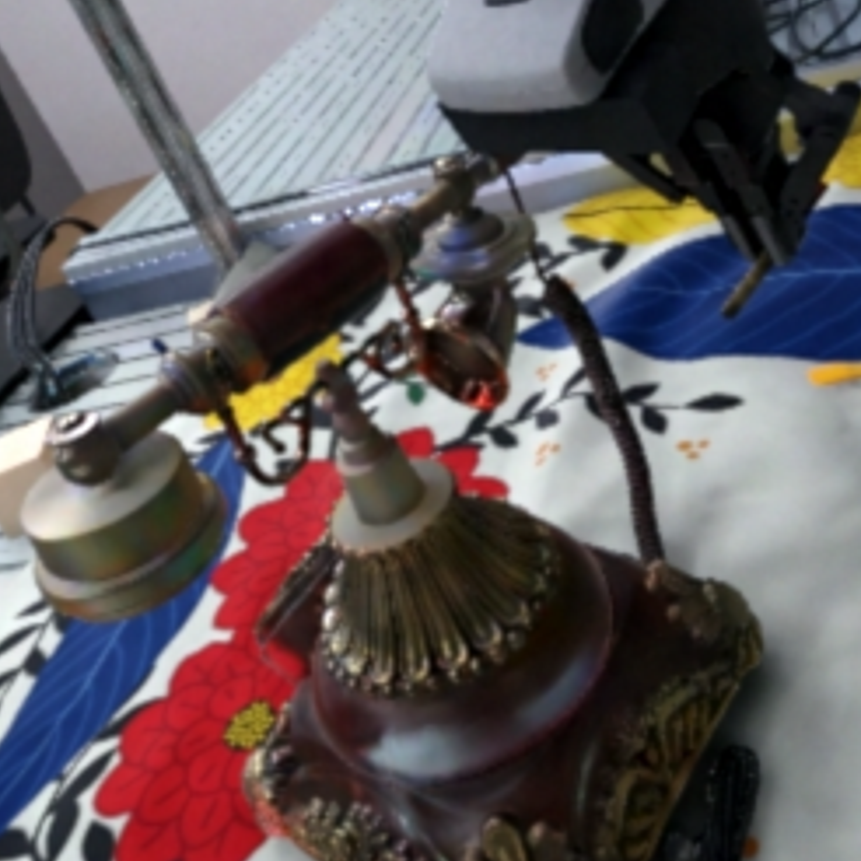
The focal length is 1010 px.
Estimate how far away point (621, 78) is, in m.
0.320
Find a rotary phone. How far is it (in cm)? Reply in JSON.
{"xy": [446, 701], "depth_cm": 37.7}
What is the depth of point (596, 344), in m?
0.489
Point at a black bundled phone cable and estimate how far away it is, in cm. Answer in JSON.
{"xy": [733, 803], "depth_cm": 39.0}
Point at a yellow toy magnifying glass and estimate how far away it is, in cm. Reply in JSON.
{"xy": [841, 369], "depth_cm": 59.5}
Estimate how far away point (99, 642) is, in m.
0.633
